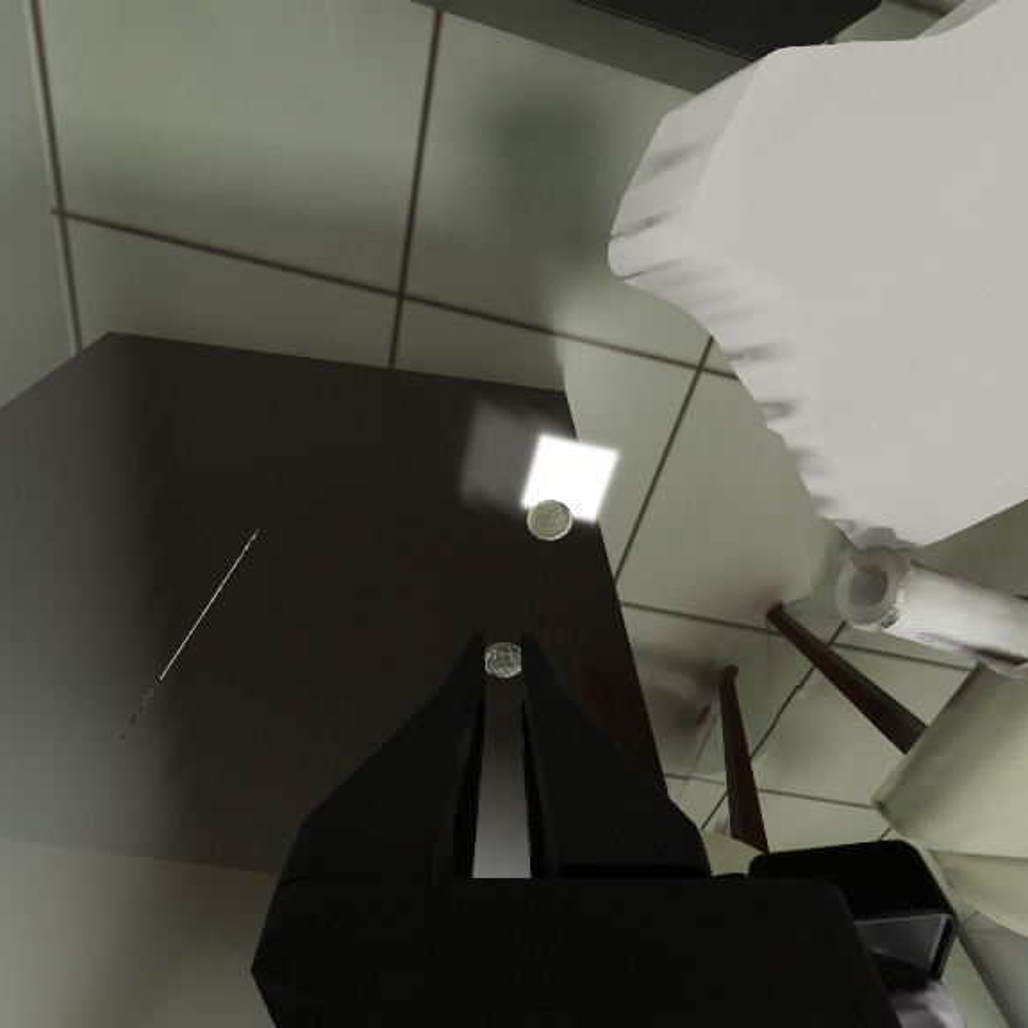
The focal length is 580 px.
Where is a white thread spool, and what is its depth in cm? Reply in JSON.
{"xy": [932, 607], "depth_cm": 13.7}
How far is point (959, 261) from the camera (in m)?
0.11
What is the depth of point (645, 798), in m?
0.08
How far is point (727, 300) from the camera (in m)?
0.12
